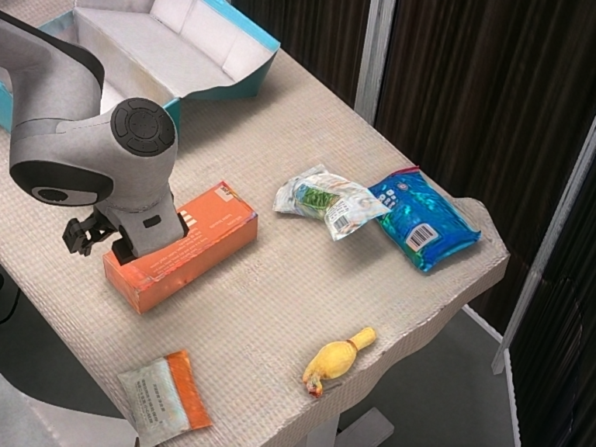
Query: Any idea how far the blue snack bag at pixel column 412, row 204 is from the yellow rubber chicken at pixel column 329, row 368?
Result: 1.0 feet
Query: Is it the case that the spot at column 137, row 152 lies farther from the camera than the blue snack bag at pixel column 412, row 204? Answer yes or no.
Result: no
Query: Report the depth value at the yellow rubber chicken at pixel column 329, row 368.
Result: 4.5 feet
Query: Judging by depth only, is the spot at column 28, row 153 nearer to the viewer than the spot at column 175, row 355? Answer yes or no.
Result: yes
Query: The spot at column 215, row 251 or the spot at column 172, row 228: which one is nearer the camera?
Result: the spot at column 172, row 228
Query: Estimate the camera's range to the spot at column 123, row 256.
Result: 3.9 feet
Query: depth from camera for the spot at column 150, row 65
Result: 5.3 feet
